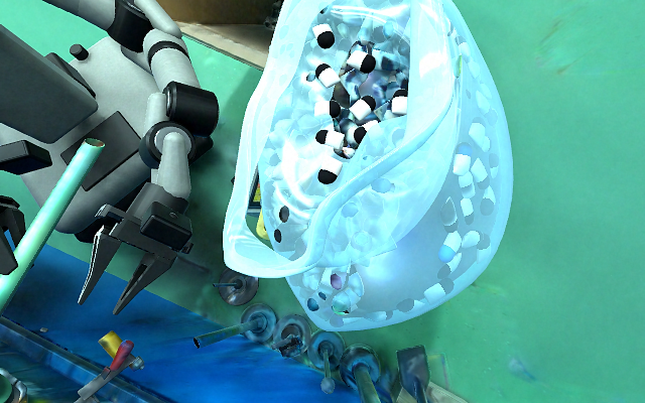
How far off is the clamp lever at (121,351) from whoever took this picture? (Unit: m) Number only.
0.382
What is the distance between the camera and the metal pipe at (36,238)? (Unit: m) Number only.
0.351
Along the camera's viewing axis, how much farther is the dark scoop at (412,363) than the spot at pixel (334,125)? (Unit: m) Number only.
0.383
